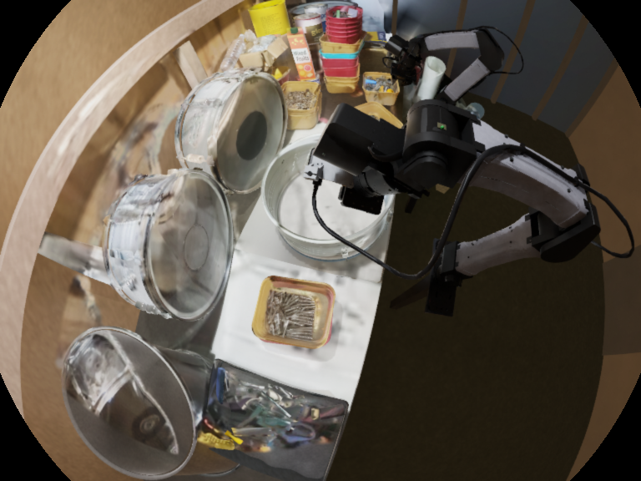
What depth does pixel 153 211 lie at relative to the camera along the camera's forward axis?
33.9 cm

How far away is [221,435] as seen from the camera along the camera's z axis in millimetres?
425

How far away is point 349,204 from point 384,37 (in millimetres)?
973

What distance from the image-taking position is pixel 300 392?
1.545 ft

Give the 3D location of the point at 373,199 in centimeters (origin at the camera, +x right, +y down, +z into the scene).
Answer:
(8.3, -6.5, 36.5)

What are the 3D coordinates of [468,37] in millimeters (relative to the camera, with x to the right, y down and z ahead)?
(428, -585, 416)

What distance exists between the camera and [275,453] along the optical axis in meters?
0.413

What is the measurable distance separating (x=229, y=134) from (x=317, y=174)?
0.337m

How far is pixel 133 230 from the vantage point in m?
0.343

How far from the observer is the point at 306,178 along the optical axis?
1.093 feet

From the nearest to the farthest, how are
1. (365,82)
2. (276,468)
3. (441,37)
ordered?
1. (276,468)
2. (441,37)
3. (365,82)

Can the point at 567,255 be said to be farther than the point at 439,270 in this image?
No

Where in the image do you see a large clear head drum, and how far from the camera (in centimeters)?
(169,220), 39.9 centimeters

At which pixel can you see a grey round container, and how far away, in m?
(134, 392), 0.366 m

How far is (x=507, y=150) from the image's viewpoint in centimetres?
17.2

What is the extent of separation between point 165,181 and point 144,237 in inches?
4.55

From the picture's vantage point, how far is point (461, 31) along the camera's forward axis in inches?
16.77

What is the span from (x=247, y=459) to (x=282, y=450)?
0.098 meters

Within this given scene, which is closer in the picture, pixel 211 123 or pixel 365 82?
pixel 211 123

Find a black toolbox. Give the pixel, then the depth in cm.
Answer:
(278,460), 40.2 cm
